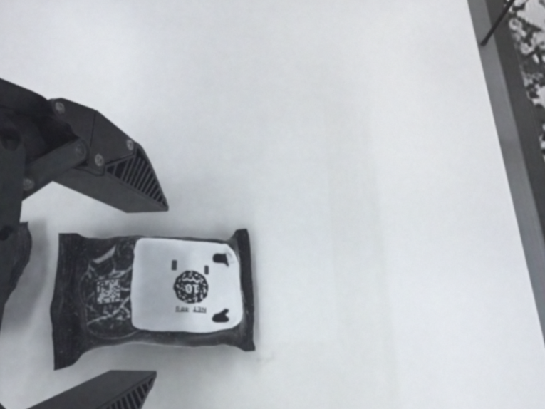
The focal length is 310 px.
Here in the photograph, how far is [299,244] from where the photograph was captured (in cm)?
26.3

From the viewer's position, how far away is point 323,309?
0.832 ft

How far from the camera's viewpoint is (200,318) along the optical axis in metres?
0.196

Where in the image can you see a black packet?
[183, 303]

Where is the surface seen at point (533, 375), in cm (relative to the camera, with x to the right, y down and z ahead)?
(23.7, 15.6, 28.4)

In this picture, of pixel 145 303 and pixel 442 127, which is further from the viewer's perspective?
pixel 442 127

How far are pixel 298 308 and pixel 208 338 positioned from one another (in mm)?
78

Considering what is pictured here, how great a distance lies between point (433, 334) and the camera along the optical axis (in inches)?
10.68

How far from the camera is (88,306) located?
0.188m

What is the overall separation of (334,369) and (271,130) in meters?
0.206

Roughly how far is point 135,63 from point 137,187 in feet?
0.573

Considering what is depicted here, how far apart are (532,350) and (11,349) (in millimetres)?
420

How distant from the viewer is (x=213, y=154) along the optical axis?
26.5 centimetres

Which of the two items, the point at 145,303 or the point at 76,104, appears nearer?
the point at 76,104

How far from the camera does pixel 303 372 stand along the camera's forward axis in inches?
9.34

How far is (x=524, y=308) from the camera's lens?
11.86 inches

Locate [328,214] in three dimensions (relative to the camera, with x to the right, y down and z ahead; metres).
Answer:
(0.050, 0.009, 0.277)

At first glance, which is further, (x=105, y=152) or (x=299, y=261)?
(x=299, y=261)
